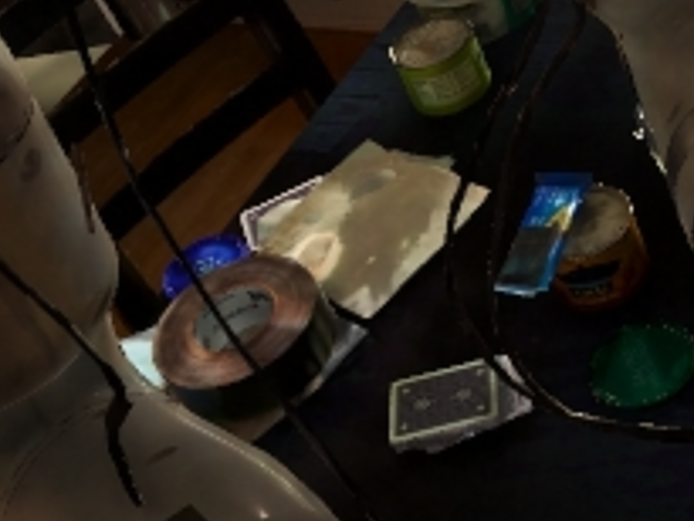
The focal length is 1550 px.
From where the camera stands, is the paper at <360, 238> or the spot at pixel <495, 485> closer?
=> The spot at pixel <495, 485>
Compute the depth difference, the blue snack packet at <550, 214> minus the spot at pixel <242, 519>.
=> ~0.65 metres
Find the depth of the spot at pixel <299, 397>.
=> ~1.31 metres
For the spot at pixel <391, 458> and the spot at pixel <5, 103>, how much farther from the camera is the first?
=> ~0.69 metres
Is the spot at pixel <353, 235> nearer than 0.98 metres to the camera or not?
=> No
